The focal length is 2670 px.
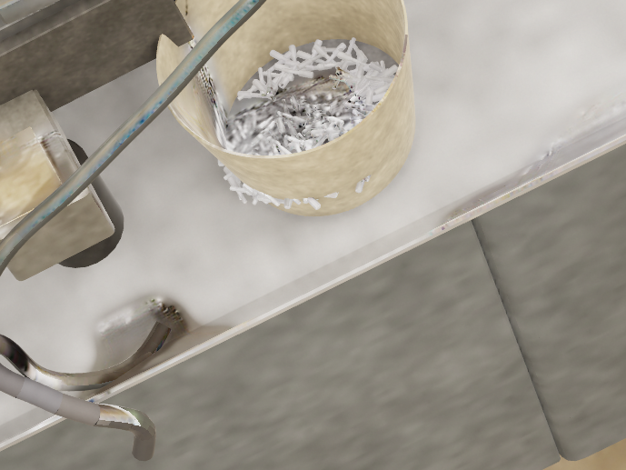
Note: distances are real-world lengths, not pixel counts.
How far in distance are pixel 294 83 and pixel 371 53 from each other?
7.3 cm

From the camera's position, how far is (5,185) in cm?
223.6

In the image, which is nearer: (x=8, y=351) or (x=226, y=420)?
(x=8, y=351)

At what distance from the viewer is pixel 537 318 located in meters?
2.70

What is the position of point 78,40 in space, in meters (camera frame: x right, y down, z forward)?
(-0.196, -0.163, 2.240)

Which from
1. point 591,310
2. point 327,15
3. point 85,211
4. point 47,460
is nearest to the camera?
point 85,211

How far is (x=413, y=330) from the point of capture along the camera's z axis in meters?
2.63

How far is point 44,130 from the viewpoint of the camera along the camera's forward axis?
225.2cm

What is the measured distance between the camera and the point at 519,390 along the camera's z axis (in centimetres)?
286.0

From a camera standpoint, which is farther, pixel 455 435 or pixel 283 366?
pixel 455 435

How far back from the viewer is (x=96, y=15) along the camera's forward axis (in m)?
2.22

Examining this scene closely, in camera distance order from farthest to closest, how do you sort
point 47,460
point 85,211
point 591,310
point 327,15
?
1. point 591,310
2. point 47,460
3. point 327,15
4. point 85,211

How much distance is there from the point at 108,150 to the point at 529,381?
33.38 inches

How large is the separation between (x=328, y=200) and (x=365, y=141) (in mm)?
99

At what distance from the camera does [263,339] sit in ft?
8.26

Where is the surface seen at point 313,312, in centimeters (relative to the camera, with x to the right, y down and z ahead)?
(0.0, 7.2, 251.1)

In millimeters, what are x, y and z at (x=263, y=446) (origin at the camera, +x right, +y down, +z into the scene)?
(-51, 215, 2716)

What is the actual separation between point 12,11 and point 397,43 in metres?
0.36

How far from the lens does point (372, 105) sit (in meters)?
2.35

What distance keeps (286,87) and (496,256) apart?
0.970 ft

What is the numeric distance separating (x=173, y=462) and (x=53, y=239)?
1.541ft

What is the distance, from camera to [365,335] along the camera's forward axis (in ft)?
8.53

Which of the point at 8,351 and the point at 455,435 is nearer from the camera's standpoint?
the point at 8,351
